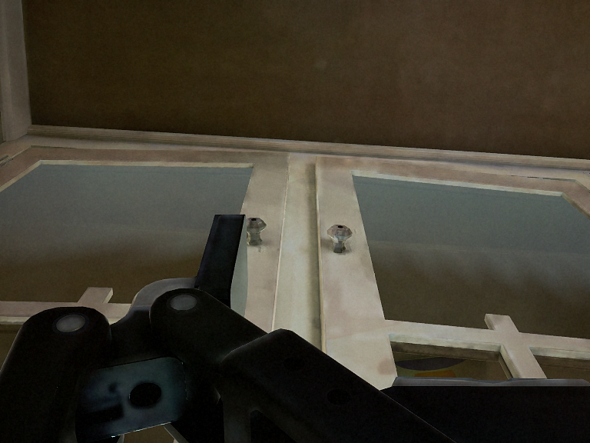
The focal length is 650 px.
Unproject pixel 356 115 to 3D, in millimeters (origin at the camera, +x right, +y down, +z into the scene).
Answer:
(118, -205, 1264)

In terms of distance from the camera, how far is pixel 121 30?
121.7cm

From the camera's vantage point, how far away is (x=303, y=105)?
4.132 feet

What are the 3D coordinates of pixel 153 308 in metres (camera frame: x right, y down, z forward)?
(-0.024, 0.015, 0.112)

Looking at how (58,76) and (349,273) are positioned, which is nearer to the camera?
(349,273)

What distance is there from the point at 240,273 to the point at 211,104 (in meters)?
1.15

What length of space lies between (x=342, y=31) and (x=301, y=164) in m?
0.27

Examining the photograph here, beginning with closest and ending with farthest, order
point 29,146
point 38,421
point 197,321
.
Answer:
point 38,421
point 197,321
point 29,146

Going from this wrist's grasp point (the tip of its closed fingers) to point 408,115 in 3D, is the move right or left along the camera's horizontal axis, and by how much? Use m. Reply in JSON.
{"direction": "right", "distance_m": 0.189}

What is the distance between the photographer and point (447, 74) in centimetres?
123.5

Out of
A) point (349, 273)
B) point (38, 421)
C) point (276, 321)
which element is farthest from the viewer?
point (349, 273)

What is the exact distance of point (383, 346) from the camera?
574 mm

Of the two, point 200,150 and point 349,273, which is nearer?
point 349,273

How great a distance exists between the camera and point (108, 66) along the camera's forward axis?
124.0 centimetres

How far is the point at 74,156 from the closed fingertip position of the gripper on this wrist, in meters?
1.05

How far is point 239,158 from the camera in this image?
1.13 metres

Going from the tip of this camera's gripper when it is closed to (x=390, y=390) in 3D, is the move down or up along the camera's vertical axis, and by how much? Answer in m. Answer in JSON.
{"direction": "down", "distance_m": 0.023}

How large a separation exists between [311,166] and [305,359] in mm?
1085

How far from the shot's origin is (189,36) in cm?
121.9

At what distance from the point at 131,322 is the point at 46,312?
0.049 feet

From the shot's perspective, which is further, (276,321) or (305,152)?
(305,152)

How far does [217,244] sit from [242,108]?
3.771 feet

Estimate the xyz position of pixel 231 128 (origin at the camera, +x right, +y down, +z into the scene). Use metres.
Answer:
(-0.124, -0.183, 1.277)

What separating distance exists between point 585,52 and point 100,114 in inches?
36.56

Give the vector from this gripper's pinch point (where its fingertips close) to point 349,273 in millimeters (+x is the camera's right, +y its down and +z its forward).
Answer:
(29, 55, 541)

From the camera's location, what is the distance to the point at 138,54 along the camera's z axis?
123.2 centimetres

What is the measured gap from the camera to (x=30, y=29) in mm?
1220
